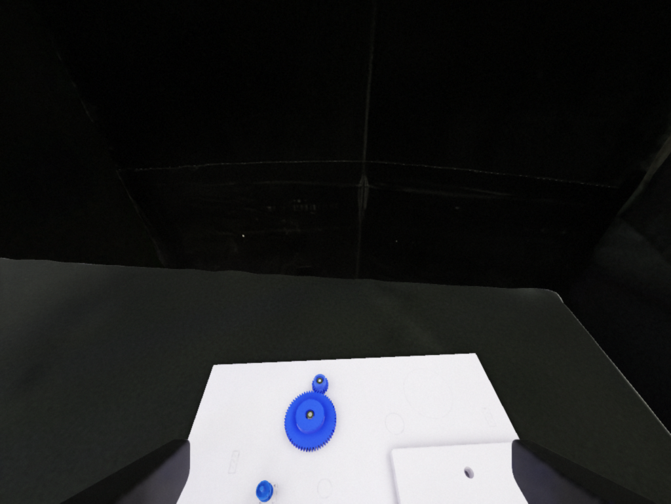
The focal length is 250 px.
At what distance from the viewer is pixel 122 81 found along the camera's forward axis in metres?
0.67

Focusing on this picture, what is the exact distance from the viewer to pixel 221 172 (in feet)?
2.67

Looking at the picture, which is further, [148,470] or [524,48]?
[524,48]

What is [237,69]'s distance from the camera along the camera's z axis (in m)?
0.68

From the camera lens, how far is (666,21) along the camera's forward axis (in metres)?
0.56

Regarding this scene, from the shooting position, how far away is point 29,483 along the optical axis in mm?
269

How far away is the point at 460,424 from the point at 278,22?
2.988ft

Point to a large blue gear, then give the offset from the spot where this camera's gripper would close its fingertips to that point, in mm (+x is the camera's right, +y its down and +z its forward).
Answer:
(318, 435), offset (-23, 153, 219)

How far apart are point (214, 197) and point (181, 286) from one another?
45.7 cm

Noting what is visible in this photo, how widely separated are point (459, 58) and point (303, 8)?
1.369 feet

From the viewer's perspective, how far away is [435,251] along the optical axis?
1.00 metres

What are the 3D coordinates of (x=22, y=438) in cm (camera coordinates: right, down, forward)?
(-37.4, 22.2, 30.1)

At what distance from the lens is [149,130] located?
73.0 centimetres

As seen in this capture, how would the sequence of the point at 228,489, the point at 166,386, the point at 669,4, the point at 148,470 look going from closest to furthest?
the point at 148,470 < the point at 228,489 < the point at 166,386 < the point at 669,4

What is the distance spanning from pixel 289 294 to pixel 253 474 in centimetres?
26.1

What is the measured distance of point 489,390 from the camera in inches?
13.13

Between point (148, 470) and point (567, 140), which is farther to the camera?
point (567, 140)

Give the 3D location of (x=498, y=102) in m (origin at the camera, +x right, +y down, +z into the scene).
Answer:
(0.449, -0.413, 0.695)
